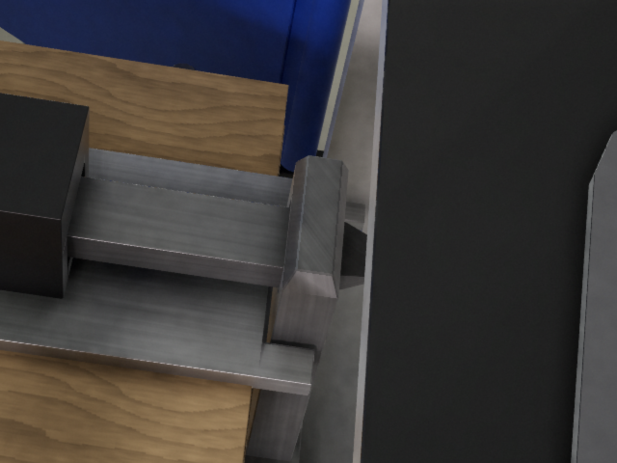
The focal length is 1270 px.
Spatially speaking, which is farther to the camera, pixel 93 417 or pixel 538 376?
pixel 93 417

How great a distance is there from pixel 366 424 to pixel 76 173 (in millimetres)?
94

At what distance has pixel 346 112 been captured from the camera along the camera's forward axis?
342mm

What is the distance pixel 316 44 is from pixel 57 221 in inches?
4.61

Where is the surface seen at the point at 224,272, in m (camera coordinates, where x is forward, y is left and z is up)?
(0.267, 0.018, -0.009)

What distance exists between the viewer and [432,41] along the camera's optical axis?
247mm

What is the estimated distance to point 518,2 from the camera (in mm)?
257

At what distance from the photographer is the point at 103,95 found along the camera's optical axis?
307mm

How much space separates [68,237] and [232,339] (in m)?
0.040

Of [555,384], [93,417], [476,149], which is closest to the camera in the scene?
[555,384]

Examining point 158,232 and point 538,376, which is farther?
point 158,232

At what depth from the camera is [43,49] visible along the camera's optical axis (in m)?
0.313

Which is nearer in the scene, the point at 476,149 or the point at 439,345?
the point at 439,345

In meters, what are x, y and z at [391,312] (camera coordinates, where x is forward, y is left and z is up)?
(0.208, -0.014, -0.013)

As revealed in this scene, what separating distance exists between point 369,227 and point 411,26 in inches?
1.82

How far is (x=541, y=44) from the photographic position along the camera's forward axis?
0.823ft

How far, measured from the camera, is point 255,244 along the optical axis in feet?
0.873

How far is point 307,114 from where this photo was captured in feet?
1.185

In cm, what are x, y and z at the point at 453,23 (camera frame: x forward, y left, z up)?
(25.1, -2.9, 4.1)

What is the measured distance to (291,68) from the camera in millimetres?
352

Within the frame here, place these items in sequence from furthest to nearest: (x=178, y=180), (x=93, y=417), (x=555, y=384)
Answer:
(x=178, y=180) > (x=93, y=417) > (x=555, y=384)

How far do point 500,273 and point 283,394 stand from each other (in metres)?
0.086

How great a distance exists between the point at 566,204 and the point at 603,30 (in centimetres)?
4.7
